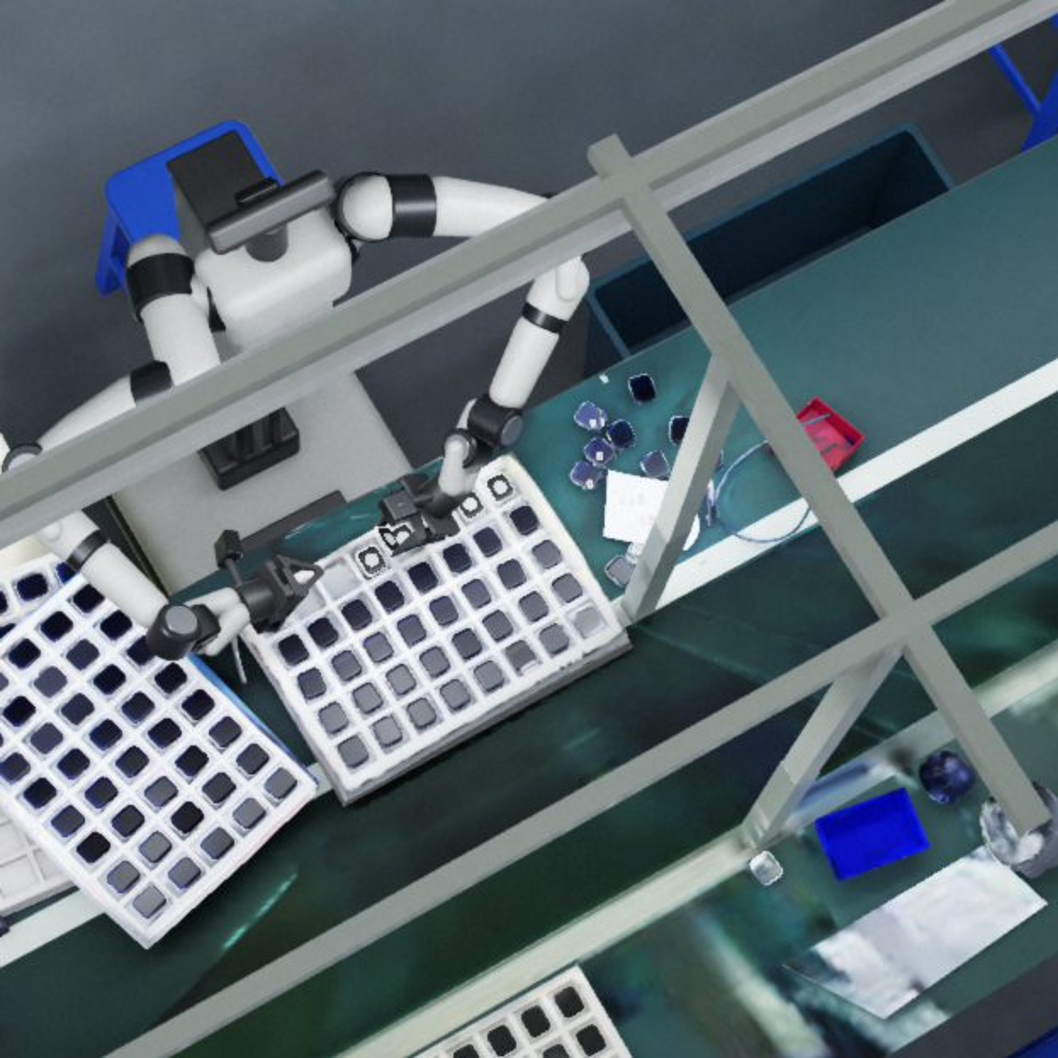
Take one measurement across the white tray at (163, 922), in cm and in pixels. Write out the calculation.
Actual size ≈ 33.7 cm
Opposite edges: (34, 842), (202, 674)
Size in pixels = √((202 - 34)² + (842 - 674)²) = 238 px
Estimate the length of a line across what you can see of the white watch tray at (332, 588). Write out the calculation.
Actual size ≈ 49.7 cm
Opposite edges: (287, 707), (573, 541)
Size in pixels = √((573 - 287)² + (707 - 541)²) = 331 px
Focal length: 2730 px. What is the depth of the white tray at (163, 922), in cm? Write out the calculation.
Distance from the camera = focal length × actual size / size in pixels = 2730 × 33.7 / 238 = 386.6 cm
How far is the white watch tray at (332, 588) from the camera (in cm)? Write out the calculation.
Distance from the camera = focal length × actual size / size in pixels = 2730 × 49.7 / 331 = 409.9 cm
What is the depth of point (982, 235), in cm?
437.7
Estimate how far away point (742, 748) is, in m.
4.09
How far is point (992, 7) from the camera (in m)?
3.30
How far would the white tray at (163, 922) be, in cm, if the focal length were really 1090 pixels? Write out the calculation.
Distance from the camera = focal length × actual size / size in pixels = 1090 × 33.7 / 238 = 154.3 cm
